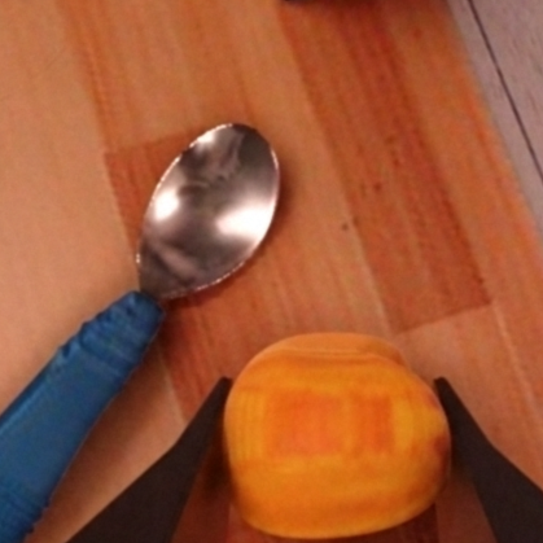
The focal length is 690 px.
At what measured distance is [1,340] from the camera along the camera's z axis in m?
0.190

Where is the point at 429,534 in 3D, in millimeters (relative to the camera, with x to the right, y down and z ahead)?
(42, 69, 172)

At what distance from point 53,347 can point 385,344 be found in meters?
0.092

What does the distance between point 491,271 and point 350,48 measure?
0.079m

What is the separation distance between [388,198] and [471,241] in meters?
0.027

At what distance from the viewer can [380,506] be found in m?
0.115

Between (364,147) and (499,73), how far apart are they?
42mm

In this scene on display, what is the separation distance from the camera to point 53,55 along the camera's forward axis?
21.2 centimetres

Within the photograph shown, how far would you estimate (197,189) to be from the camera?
0.643 ft

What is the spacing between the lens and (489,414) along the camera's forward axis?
0.179 meters

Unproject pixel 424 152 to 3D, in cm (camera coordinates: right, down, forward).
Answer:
(4.5, -3.4, 20.0)

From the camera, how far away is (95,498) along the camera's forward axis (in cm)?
17.8

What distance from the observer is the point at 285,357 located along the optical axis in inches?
5.47

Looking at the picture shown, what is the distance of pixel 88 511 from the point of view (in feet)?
0.581

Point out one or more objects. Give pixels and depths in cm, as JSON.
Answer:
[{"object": "spoon", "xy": [43, 423], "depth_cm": 16.4}]
